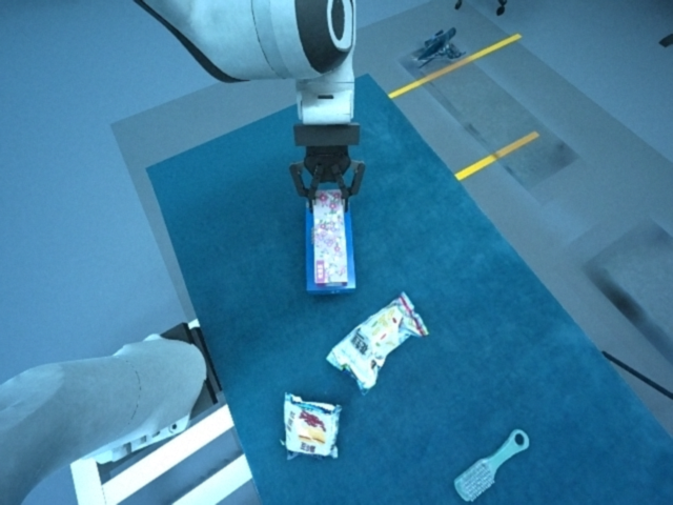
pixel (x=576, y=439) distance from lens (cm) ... 42.7
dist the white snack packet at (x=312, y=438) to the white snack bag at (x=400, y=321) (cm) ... 25.1
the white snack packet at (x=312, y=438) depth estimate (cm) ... 39.5
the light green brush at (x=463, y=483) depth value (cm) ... 39.4
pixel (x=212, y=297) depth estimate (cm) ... 49.9
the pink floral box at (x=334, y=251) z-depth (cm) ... 42.1
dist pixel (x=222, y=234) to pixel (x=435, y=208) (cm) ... 52.5
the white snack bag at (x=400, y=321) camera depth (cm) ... 43.5
